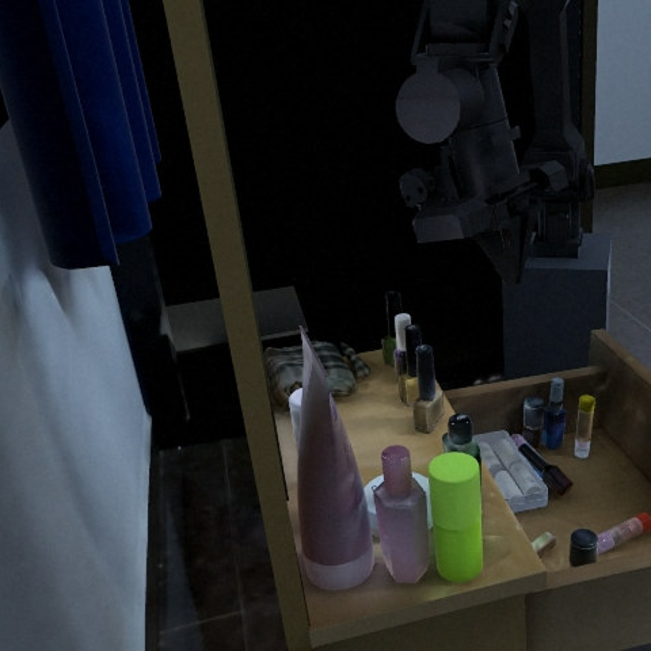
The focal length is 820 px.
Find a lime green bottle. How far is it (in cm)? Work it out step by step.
Location: (464, 558)
Edges: (435, 552), (482, 548)
Apparent size = sqrt((482 - 435)**2 + (552 - 548)**2) = 47 px
True size ~ 3.3 cm
Depth = focal length * true size / apparent size = 820 * 3.3 / 47 = 57.6 cm
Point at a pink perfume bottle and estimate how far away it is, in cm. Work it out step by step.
Location: (404, 547)
Edges: (379, 534), (428, 528)
Apparent size = sqrt((428 - 379)**2 + (534 - 528)**2) = 49 px
True size ~ 3.4 cm
Depth = focal length * true size / apparent size = 820 * 3.4 / 49 = 56.9 cm
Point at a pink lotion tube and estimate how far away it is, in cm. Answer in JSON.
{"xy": [342, 494], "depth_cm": 53.1}
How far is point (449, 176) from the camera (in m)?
0.758
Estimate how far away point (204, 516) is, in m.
1.671
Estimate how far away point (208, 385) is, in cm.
209.0
